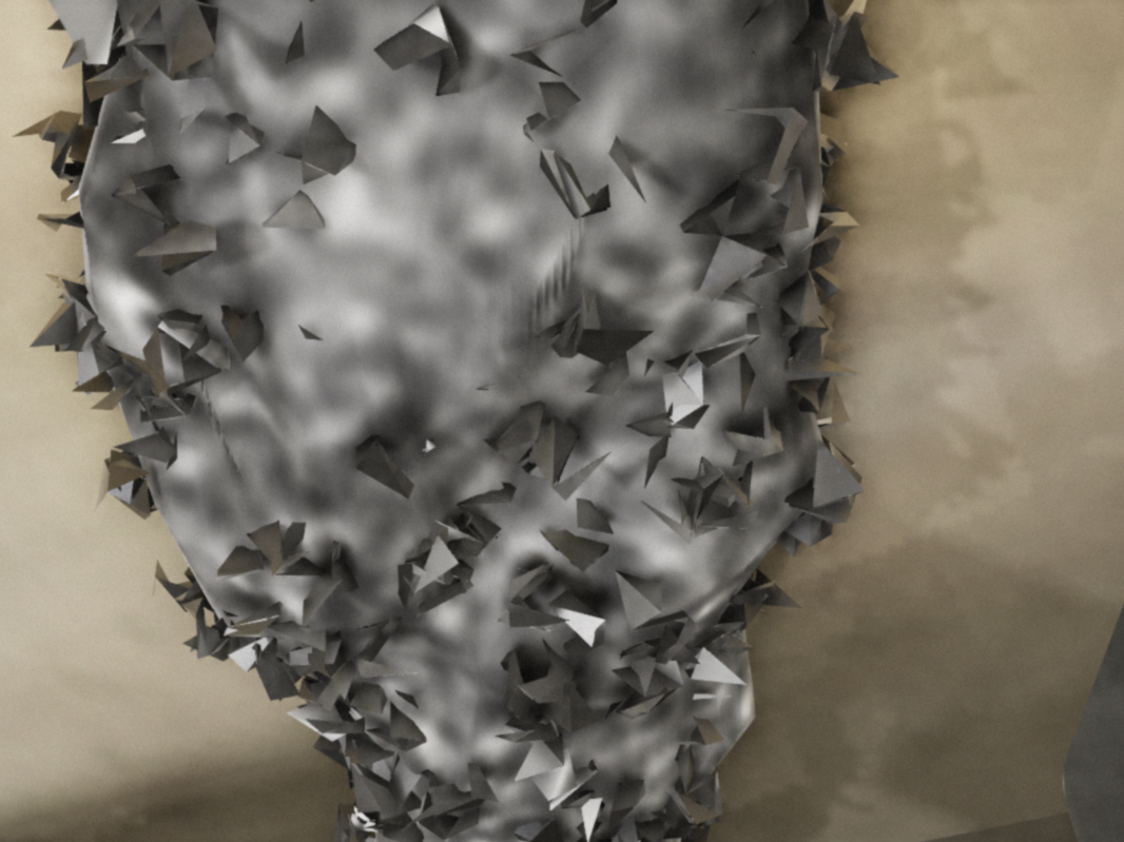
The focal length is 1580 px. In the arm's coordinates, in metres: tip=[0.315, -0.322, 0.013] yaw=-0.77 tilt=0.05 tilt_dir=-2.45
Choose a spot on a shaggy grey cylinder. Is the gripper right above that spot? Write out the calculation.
Shaggy grey cylinder: at (589, 306)
Where the gripper would land: (466, 328)
Gap right in the image ≈ 0.008 m
Gap up in the image ≈ 0.003 m
Image right, in the arm's axes = (cos(yaw), sin(yaw)) = (cos(-0.77), sin(-0.77)) = (0.718, -0.696)
Image up, in the arm's axes = (-sin(yaw), cos(yaw)) = (0.696, 0.718)
Move = gap right * image right + gap up * image up = 0.008 * (0.718, -0.696) + 0.003 * (0.696, 0.718) = (0.008, -0.003) m
New position = tip + move = (0.315, -0.322) + (0.008, -0.003) = (0.323, -0.325) m
Distance to move = sqrt(0.008^2 + (-0.003)^2) = 0.009 m
Lined up (within 0.02 m)? 0.009 < 0.02, so yes
